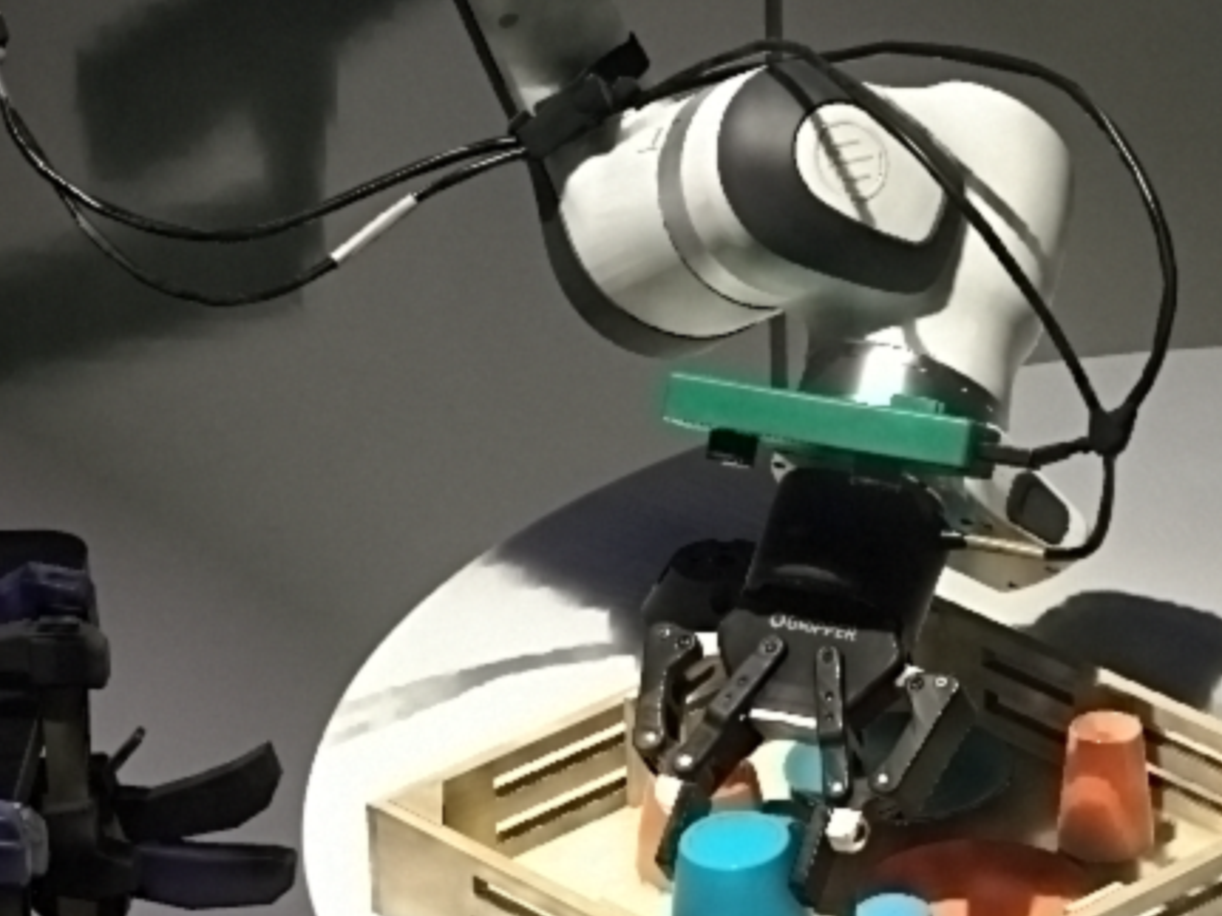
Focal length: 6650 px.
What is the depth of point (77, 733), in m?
2.932
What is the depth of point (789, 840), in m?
2.658
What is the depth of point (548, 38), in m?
2.754
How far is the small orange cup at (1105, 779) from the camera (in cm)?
277.5
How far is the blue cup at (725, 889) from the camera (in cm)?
271.8
